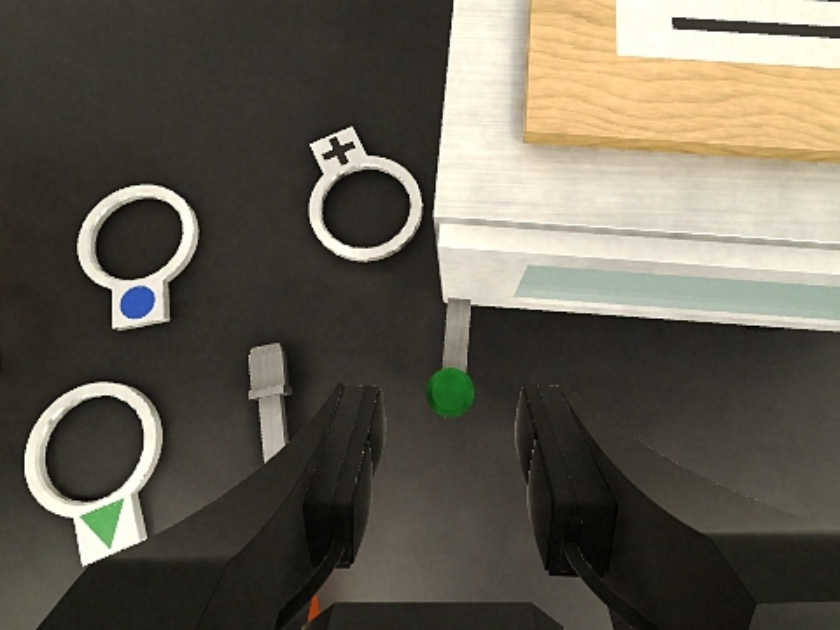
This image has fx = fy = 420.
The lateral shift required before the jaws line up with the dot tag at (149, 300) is 15.5 cm to the left.
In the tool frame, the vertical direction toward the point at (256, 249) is up.
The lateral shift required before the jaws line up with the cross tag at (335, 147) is 6.6 cm to the left.
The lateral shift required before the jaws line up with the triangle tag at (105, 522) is 15.7 cm to the left.
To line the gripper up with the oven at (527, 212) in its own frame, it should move 2.3 cm to the right and 5.2 cm up.
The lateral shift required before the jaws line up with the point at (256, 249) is 10.6 cm to the left.
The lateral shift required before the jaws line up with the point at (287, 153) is 9.4 cm to the left.
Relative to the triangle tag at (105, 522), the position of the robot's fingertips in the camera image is higher.
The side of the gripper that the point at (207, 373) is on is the left.
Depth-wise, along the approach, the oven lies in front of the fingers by 2.6 cm.
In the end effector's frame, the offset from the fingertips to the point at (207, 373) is 12.3 cm to the left, 3.5 cm down and 8.4 cm forward.
